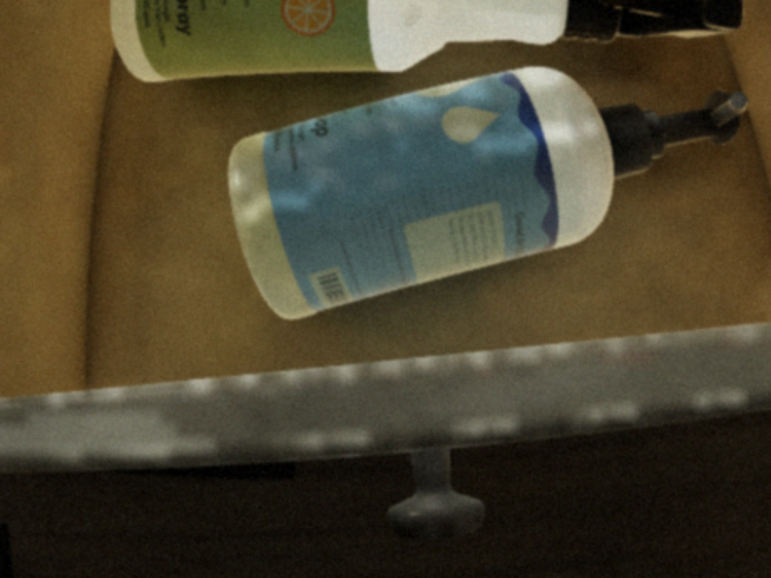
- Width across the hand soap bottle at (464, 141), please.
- Around 6.3 centimetres across.
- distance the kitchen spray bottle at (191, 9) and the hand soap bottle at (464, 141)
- Best guess: 12.9 centimetres.
